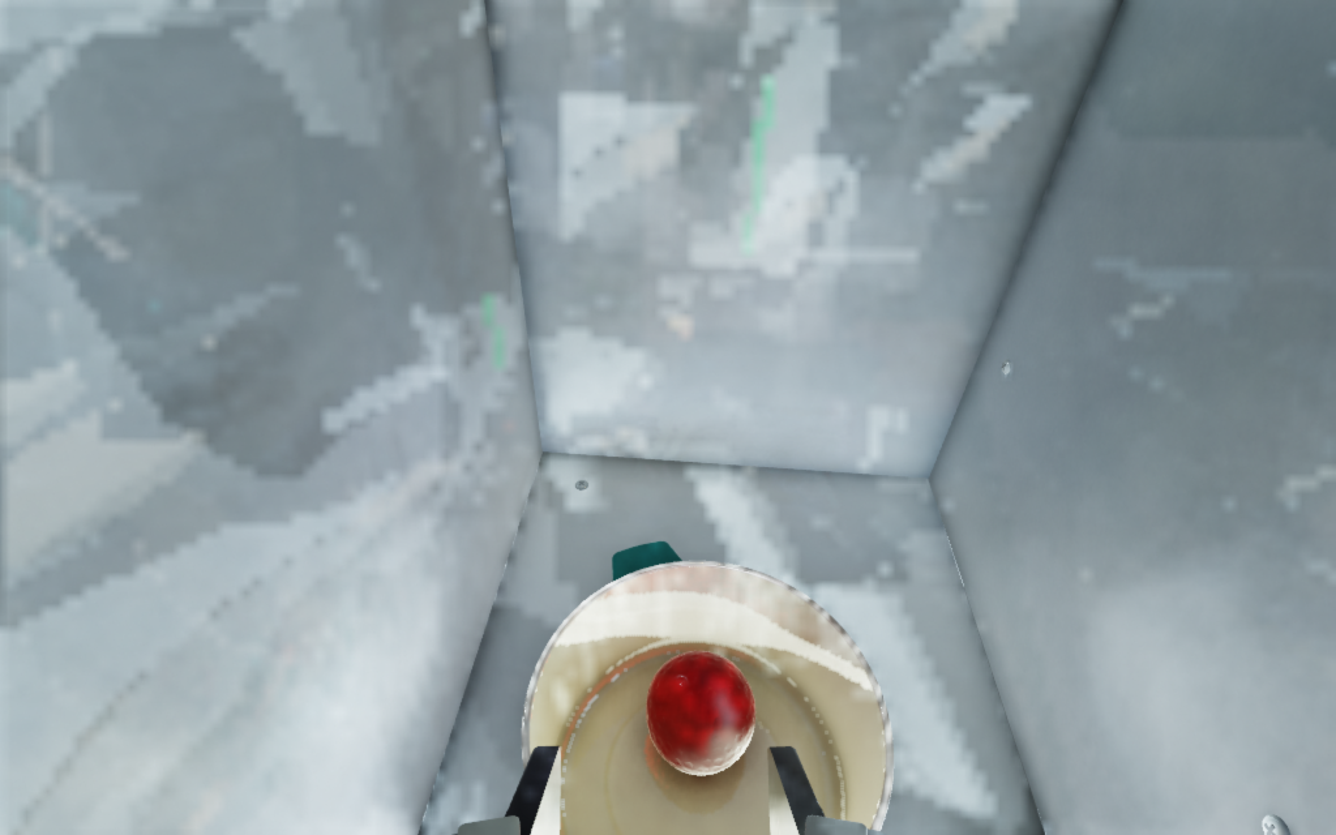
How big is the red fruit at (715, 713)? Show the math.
Actual size ~ 4.2 cm
Opposite edges: (646, 713), (755, 713)
Size in pixels = 755 - 646 = 109 px
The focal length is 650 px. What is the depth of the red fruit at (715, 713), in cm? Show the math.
Distance = focal length * actual size / size in pixels = 650 * 4.2 / 109 = 25.0 cm
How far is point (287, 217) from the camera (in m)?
0.142
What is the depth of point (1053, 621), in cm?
25.4
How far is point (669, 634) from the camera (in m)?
0.296
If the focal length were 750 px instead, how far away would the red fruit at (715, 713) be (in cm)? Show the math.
Distance = focal length * actual size / size in pixels = 750 * 4.2 / 109 = 28.9 cm
